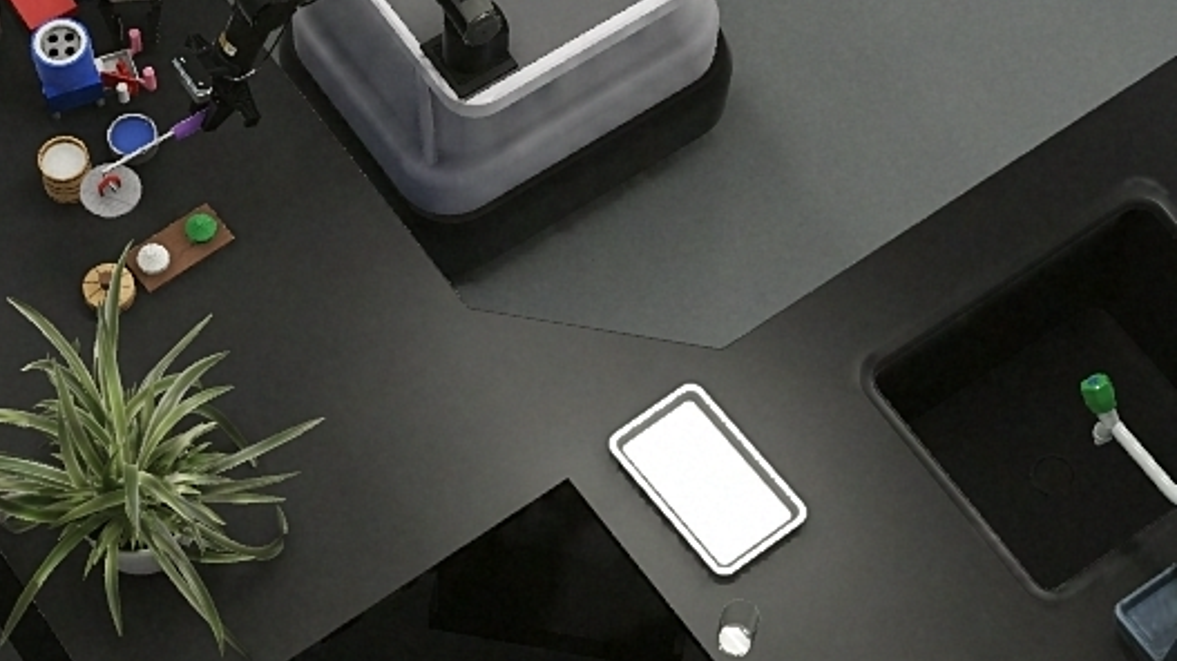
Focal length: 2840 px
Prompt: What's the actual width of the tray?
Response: 0.5 ft

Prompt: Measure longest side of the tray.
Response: 0.8 ft

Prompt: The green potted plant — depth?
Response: 12.4 ft

